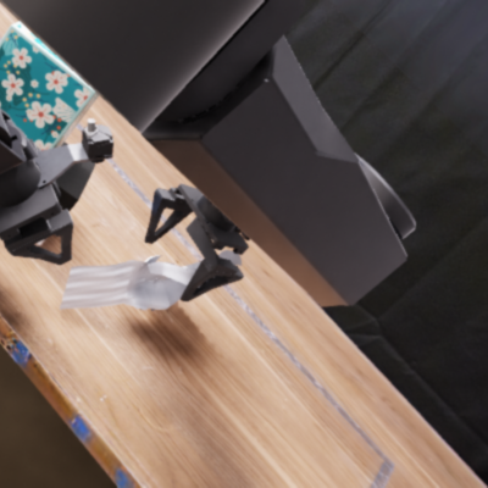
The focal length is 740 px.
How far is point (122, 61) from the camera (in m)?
0.27
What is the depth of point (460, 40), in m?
1.28
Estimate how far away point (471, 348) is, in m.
1.33
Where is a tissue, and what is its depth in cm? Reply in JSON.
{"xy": [162, 278], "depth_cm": 95.3}
